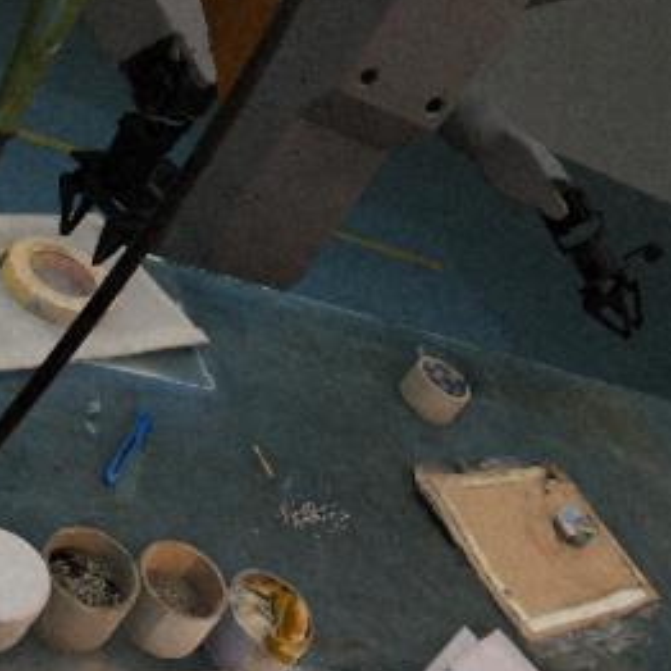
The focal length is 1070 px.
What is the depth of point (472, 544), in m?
1.282
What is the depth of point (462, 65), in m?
1.467
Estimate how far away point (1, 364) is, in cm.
107.3
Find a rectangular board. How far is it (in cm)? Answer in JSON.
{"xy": [518, 518], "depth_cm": 138.9}
